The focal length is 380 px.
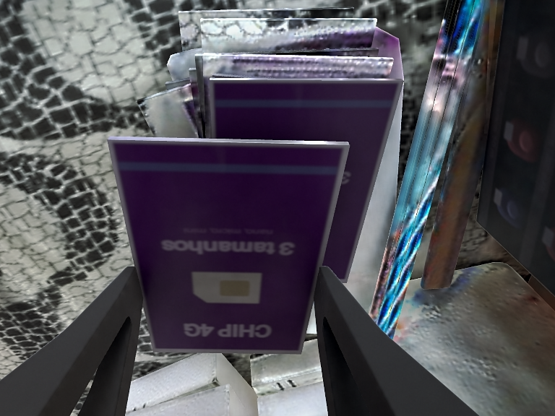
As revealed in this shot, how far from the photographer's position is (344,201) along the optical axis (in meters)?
0.14

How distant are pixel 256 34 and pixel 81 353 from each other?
106 mm

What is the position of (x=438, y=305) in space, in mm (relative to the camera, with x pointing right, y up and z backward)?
(81, -50, -203)

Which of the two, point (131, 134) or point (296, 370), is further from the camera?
point (296, 370)

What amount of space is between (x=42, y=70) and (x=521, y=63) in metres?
0.17

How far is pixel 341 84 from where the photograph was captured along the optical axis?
11.5 cm

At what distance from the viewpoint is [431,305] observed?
20.3 centimetres

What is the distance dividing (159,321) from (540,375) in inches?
6.07

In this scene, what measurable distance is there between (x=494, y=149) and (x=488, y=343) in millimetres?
89

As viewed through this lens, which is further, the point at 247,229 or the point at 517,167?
the point at 517,167

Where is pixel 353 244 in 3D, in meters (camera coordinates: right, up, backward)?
(0.030, -0.015, -0.158)

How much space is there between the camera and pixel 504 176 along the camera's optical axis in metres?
0.15

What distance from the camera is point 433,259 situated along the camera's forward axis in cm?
17.8

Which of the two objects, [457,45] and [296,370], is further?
[296,370]

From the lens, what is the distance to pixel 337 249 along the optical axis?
0.16 meters

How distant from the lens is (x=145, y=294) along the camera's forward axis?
12.1 centimetres

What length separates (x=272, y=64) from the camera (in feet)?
0.38
